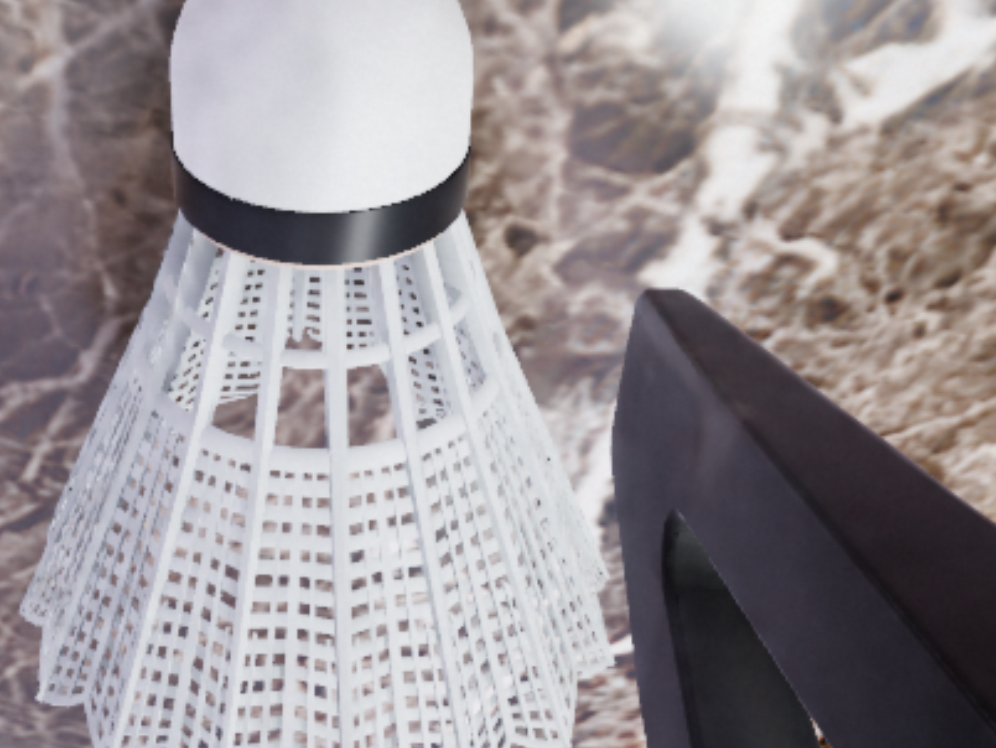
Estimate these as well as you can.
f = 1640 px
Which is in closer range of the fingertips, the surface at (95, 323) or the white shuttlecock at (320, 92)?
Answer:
the white shuttlecock at (320, 92)
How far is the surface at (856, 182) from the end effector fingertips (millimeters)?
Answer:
89 mm
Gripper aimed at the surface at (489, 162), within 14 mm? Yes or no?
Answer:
no
